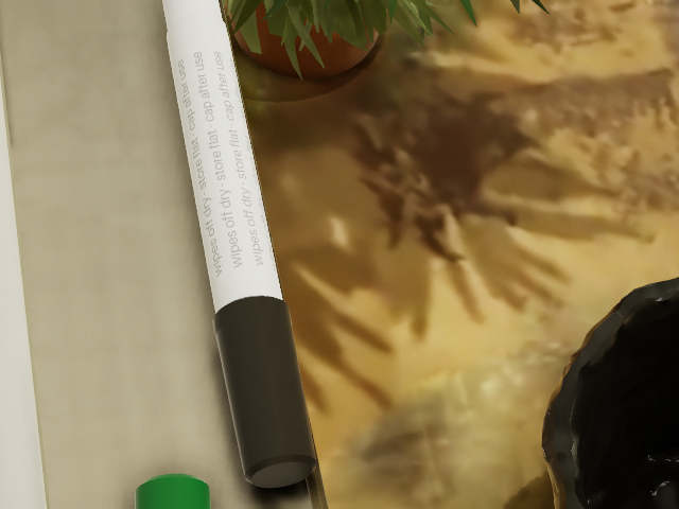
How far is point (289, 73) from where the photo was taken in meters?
1.402

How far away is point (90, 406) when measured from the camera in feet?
1.101

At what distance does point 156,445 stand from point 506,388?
3.085ft

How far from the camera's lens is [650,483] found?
3.846ft

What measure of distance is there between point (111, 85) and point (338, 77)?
40.86 inches

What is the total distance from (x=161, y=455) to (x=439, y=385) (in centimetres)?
93.0

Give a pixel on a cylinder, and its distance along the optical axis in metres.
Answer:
(253, 361), 0.324 metres

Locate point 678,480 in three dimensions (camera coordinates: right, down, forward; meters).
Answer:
(0.269, 0.180, 1.179)

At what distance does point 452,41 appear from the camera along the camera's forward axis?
1.440 meters

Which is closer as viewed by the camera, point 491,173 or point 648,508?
point 648,508

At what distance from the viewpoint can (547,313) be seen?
50.81 inches

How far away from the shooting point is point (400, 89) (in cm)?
140.7

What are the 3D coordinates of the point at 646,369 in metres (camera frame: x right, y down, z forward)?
(0.221, 0.083, 1.072)

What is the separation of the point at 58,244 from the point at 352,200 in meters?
0.987

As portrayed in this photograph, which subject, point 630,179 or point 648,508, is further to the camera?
point 630,179

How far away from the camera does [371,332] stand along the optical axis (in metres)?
1.272

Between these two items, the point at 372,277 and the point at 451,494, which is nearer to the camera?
the point at 451,494

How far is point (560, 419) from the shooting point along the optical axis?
960mm

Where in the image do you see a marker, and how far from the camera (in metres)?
(213, 181), 0.349 metres
